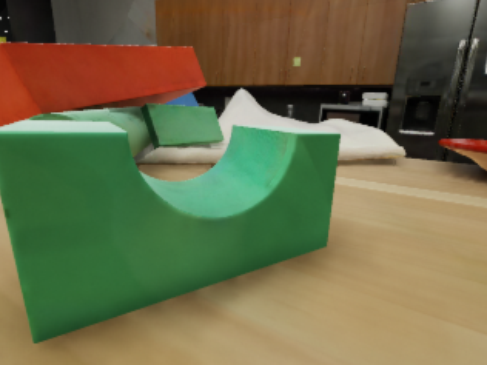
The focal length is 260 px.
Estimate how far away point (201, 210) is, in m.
0.06
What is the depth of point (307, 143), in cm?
7.0
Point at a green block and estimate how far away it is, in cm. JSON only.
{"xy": [71, 228], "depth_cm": 4.5}
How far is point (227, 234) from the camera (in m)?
0.06
